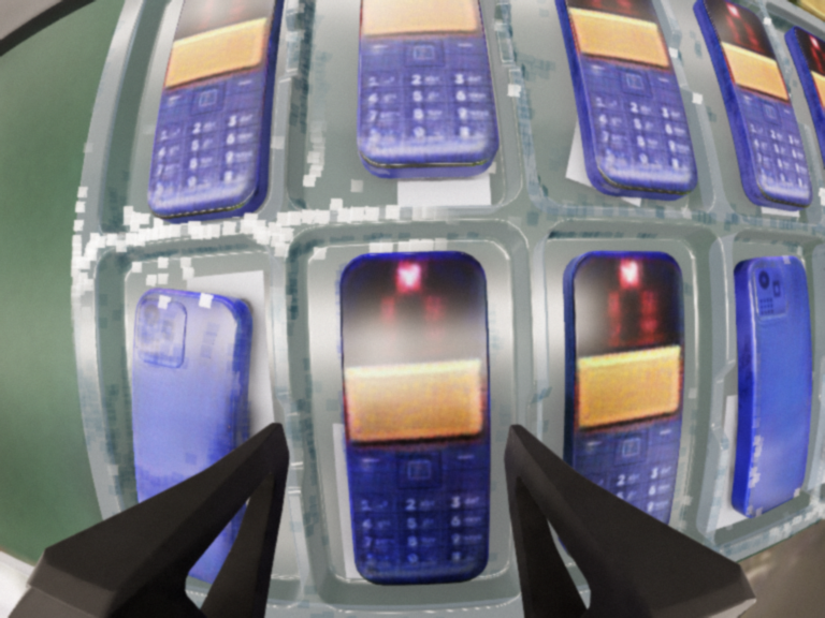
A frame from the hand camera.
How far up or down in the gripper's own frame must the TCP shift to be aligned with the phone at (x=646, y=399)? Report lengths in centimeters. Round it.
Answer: It's 1 cm down in the gripper's frame.
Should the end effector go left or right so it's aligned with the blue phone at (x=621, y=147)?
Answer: Right for the blue phone at (x=621, y=147).
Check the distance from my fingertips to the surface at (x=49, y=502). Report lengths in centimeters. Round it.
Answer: approx 22 cm
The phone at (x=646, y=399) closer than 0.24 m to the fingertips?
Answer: yes
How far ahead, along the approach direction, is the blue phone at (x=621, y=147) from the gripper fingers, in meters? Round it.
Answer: About 0.07 m, forward only.
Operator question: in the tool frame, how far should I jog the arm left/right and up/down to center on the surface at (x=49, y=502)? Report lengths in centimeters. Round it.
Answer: You'd move 21 cm left and 9 cm down.
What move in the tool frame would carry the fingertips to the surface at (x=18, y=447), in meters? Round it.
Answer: It's 0.23 m left, 0.06 m down and 0.02 m forward in the gripper's frame.
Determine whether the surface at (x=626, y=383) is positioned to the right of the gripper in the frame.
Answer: yes
